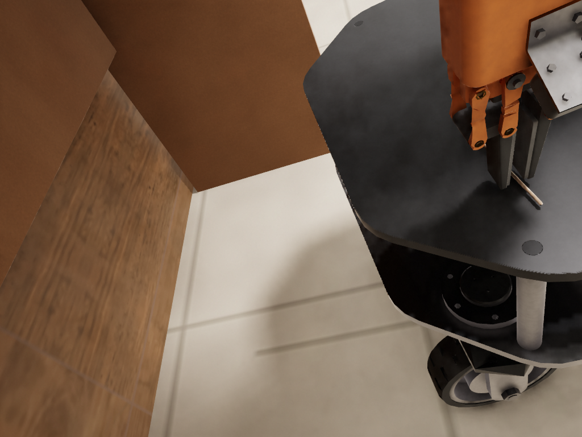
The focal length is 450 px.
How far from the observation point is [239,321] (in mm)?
850

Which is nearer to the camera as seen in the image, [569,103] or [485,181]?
[569,103]

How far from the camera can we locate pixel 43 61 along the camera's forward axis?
2.196 feet

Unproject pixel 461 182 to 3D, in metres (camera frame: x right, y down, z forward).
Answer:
(0.138, -0.029, 0.366)

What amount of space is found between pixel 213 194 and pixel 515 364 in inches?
31.87

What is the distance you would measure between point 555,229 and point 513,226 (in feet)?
0.08

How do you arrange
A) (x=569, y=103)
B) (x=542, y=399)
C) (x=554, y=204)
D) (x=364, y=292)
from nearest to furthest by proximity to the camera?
(x=569, y=103) → (x=554, y=204) → (x=542, y=399) → (x=364, y=292)

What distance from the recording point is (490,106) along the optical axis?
0.29m

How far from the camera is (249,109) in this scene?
97.8 cm

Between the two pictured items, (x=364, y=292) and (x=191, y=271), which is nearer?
(x=364, y=292)

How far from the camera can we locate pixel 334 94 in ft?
1.68

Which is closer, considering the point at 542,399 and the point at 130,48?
the point at 542,399

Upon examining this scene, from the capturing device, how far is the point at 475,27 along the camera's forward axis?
0.684 ft

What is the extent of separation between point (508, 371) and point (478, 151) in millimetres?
245

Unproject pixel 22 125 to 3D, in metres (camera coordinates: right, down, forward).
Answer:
(-0.354, -0.123, 0.599)

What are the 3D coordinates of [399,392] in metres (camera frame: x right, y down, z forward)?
(0.159, 0.255, 0.665)

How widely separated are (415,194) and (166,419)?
2.044 feet

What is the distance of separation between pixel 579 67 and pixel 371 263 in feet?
2.07

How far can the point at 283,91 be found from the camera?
94.8 centimetres

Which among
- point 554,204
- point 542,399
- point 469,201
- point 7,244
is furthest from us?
point 542,399

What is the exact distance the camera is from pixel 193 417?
2.482ft

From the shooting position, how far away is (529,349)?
39.9cm

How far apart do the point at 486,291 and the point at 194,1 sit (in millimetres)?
692
